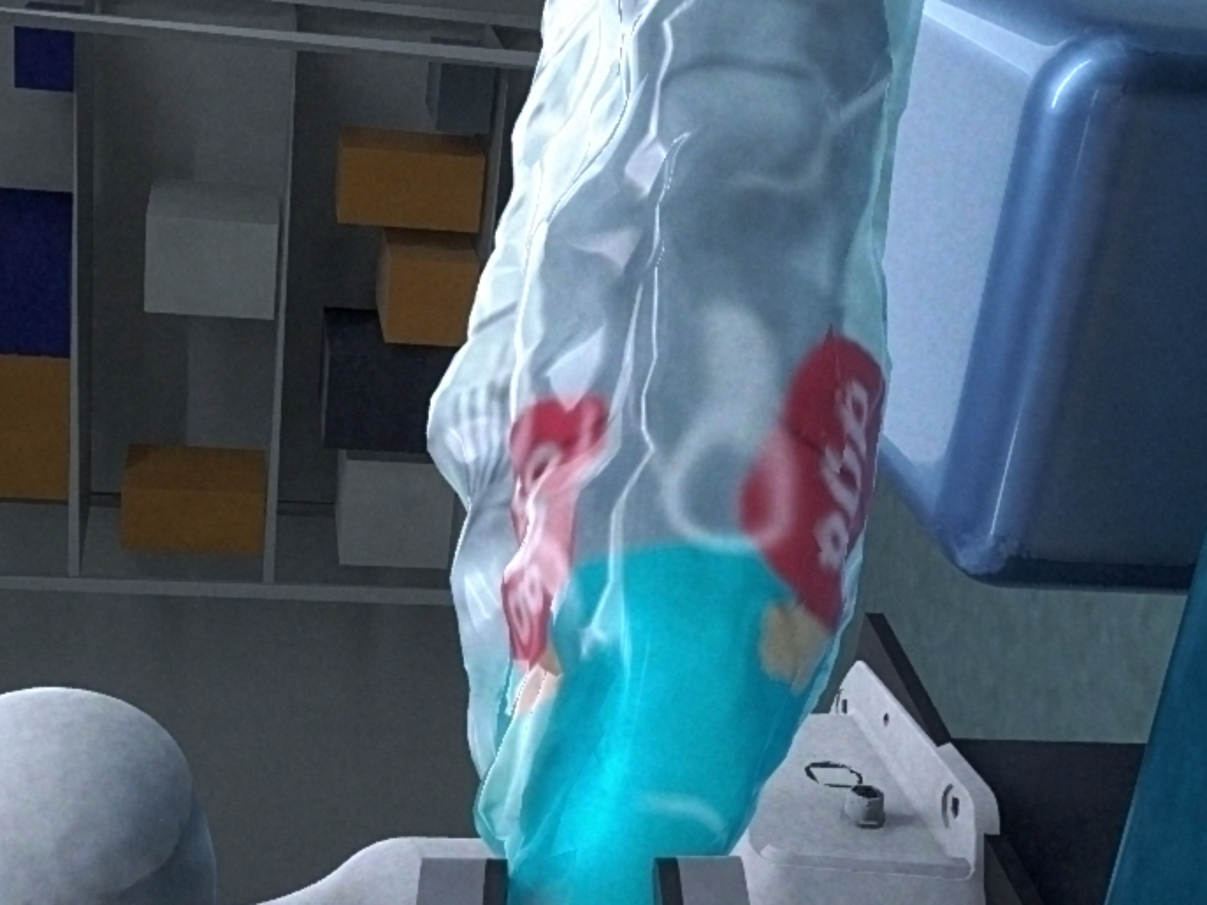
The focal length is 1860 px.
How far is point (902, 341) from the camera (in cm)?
73.4
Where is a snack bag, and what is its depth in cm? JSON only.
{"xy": [694, 645], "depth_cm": 16.2}
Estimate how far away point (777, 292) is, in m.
0.176
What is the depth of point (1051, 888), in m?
0.671
